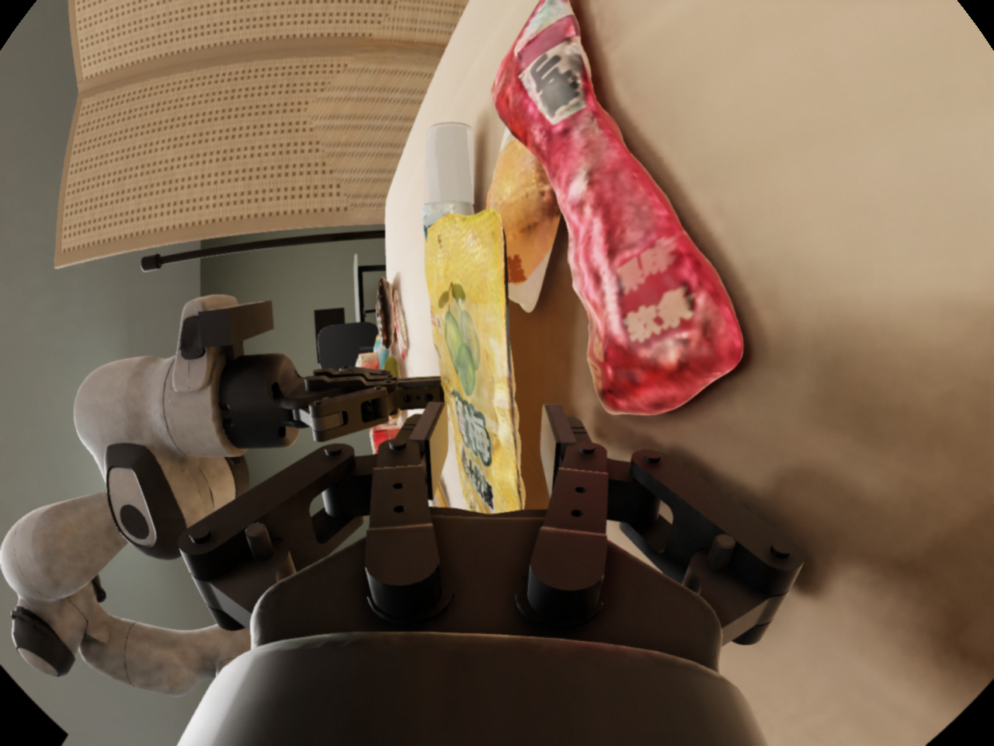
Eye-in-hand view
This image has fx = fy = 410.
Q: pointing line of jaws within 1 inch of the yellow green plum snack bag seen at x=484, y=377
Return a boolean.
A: True
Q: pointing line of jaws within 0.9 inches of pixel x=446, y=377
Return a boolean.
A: False
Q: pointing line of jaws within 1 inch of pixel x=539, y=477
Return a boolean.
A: False
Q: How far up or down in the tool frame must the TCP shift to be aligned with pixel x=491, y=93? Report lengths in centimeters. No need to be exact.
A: Move the gripper 15 centimeters up.
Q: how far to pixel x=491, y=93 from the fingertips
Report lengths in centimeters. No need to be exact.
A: About 16 centimeters straight-line.
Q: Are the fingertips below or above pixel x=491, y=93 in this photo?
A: The fingertips appear below pixel x=491, y=93 in the photo.
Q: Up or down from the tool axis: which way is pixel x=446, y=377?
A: Move down.
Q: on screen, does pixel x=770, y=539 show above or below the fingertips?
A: Pixel x=770, y=539 appears below the fingertips in the photo.
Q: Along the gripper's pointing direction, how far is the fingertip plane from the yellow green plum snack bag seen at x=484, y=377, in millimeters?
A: 30 millimeters ahead.
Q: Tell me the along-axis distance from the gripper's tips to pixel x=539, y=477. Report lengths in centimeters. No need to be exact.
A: 5 centimeters ahead.
